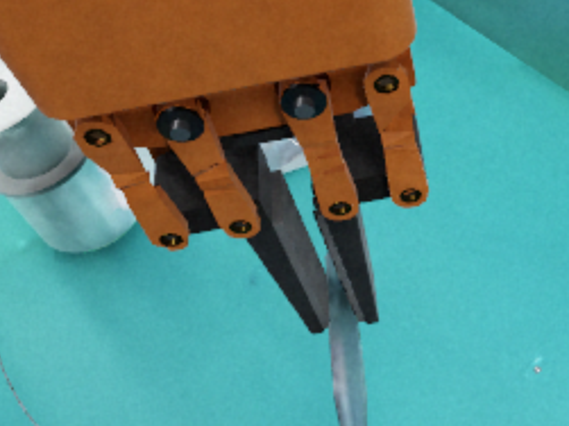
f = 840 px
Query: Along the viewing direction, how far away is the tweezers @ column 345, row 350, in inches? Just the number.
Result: 10.8
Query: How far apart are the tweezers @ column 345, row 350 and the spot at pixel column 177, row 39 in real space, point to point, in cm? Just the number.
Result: 13.4
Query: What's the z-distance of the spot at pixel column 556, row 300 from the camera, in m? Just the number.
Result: 0.366
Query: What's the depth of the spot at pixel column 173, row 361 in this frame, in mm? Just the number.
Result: 403
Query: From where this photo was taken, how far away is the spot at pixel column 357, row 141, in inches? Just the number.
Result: 9.1
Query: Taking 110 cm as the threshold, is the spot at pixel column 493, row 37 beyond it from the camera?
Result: no
